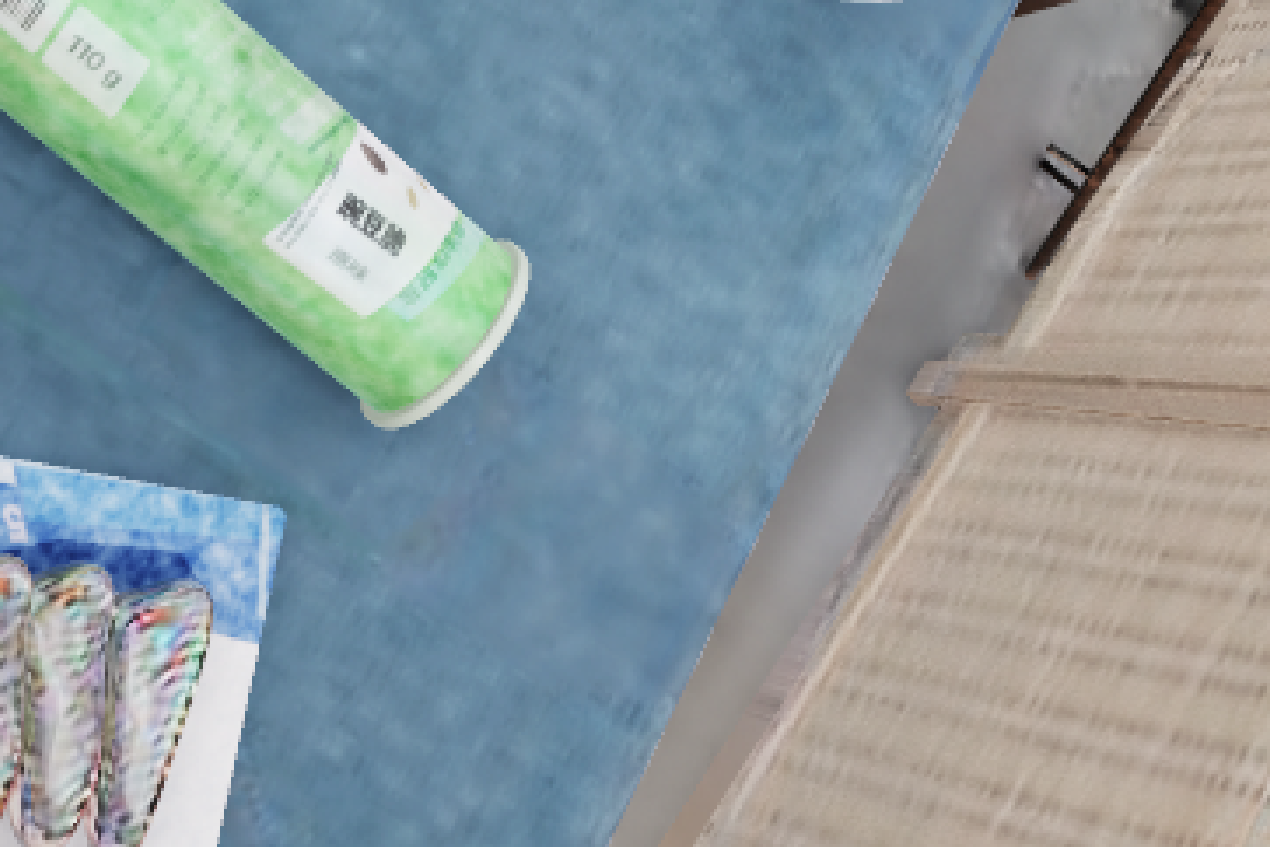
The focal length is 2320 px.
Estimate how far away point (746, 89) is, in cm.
83.0
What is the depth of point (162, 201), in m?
0.66
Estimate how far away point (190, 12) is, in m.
0.65
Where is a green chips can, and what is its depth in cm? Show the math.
Pixel: (421, 278)
Edge pixels: (123, 206), (268, 42)
Size in the image = √((268 - 123)² + (206 - 42)²) = 219 px
Real size ≈ 6.3 cm
Distance = focal length × real size / size in the image = 2320 × 6.3 / 219 = 66.7 cm
